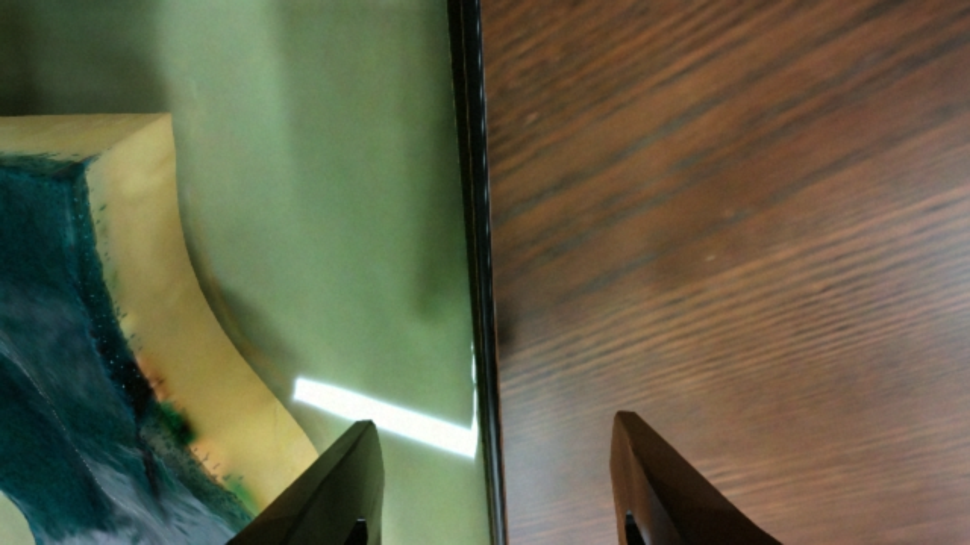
(1) Which way is pixel (x=131, y=0) from the gripper, left or right?
Solution: Left.
(2) Is pixel (x=258, y=56) rightward of where the gripper currently is?
Solution: No.
(3) The gripper should point straight at pixel (x=657, y=146). How far must it move in each in-plane direction? Say it as you would aloud.
Solution: Three centimetres to the right; five centimetres up.
(4) How far is pixel (x=258, y=56) from the tool's pointing line, up or down, in the wrist camera image? Say it as you would aloud.
Solution: Six centimetres up.
(5) Please tell me the depth of pixel (x=131, y=0) as seen from the camera. Say it as you would aloud.
Solution: Nine centimetres.
(6) in gripper-cam coordinates, is pixel (x=131, y=0) an up move or a down move?
Solution: Up.
